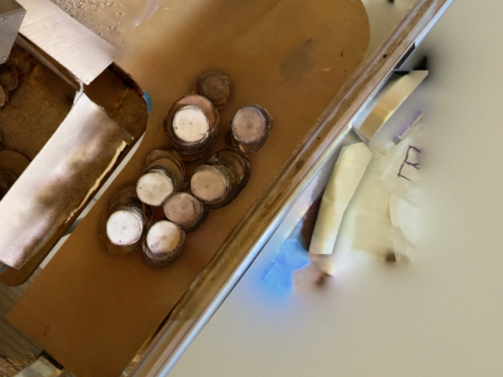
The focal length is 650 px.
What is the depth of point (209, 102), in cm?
81.6
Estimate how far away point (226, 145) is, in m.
0.878
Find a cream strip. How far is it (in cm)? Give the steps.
Location: (329, 220)
Edges: (314, 253), (360, 142)
Span in the image = √((360 - 314)² + (253 - 142)²) = 120 px
Actual span ≈ 13.4 cm
Distance from the camera = focal length · actual span / span in the image = 650 · 13.4 / 120 = 72.6 cm
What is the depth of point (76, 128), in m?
0.827
